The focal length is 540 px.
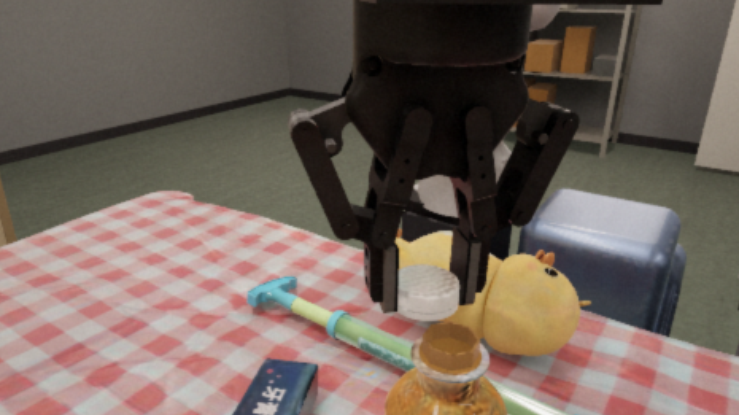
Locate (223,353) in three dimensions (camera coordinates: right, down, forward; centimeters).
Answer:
(-15.2, 15.2, 56.3)

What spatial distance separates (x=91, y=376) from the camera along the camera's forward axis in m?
0.53

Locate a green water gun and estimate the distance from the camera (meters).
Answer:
(398, 355), 0.527 meters

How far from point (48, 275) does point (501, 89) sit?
0.69 m

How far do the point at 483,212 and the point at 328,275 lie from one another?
18.76 inches

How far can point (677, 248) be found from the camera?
0.91 metres

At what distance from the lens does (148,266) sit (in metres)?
0.73

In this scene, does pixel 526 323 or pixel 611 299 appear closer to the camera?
pixel 526 323

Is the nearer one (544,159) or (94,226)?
(544,159)

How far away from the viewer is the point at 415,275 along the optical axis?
0.932 feet

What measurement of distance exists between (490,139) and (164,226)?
2.376 feet

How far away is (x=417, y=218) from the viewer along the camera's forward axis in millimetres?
906

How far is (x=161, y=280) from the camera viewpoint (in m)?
0.70

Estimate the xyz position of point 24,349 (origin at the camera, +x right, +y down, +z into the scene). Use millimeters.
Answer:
(-362, 149, 566)

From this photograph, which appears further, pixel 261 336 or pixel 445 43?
pixel 261 336

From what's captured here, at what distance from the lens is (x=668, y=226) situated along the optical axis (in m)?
0.81

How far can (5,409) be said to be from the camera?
19.06 inches

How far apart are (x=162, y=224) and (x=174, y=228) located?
0.96 inches
